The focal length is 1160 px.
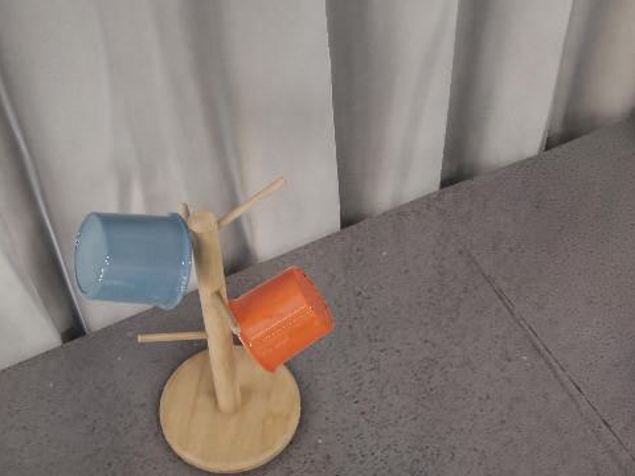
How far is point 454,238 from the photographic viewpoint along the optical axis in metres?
1.208

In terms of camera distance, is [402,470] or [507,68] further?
[507,68]

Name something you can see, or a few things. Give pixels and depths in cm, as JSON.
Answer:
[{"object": "blue cup", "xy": [151, 275], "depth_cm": 84.1}, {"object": "orange cup", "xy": [294, 315], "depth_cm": 96.3}, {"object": "wooden cup tree", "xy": [226, 405], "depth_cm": 106.2}]

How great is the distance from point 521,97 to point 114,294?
0.535m

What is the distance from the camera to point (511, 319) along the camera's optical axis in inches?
45.10

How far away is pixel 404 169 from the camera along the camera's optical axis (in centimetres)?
118.5

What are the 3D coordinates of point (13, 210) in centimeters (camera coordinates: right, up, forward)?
(-27.2, 2.4, 104.4)

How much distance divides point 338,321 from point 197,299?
0.144 m

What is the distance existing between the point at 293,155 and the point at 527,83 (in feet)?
0.914

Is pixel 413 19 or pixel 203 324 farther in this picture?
pixel 203 324

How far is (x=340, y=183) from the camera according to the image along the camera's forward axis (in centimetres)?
121.5

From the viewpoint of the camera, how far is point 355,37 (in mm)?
1045

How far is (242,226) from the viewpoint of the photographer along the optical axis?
1.206 meters

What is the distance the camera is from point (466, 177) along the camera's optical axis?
1.310 metres

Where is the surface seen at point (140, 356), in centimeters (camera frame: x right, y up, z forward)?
(-17.1, -11.5, 112.8)

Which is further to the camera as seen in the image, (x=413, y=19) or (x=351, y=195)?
(x=351, y=195)

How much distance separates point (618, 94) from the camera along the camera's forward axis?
4.268 feet

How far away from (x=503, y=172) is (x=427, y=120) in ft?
0.563
